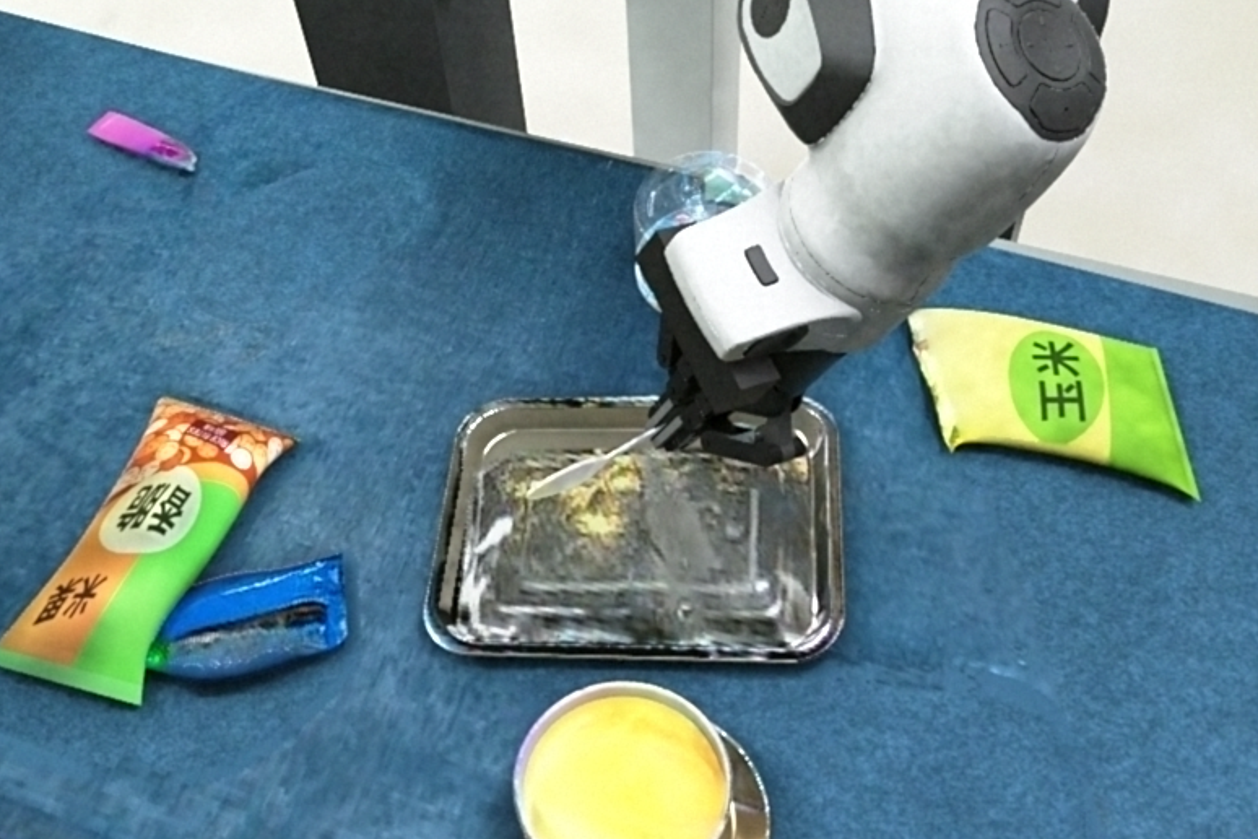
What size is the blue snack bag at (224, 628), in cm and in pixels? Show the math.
Real span ≈ 12.6 cm
Opposite edges: (151, 642), (345, 605)
Span in the image = sqrt((345 - 151)^2 + (642 - 605)^2) = 197 px
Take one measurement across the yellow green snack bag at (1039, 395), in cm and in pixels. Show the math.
Real span ≈ 16.3 cm
Opposite edges: (921, 371), (1178, 423)
Span in the image = sqrt((1178 - 921)^2 + (423 - 371)^2) = 262 px
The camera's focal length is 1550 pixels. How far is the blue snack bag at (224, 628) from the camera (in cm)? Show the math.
Depth = focal length * real span / span in the image = 1550 * 12.6 / 197 = 99.1 cm
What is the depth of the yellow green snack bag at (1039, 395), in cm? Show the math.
Depth = focal length * real span / span in the image = 1550 * 16.3 / 262 = 96.4 cm
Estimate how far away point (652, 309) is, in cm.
110.3
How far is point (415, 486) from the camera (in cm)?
105.1
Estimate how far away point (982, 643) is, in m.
0.947
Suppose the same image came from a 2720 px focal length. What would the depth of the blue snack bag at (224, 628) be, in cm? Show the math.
Depth = focal length * real span / span in the image = 2720 * 12.6 / 197 = 174.0 cm
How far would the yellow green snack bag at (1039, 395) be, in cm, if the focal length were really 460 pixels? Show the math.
Depth = focal length * real span / span in the image = 460 * 16.3 / 262 = 28.6 cm
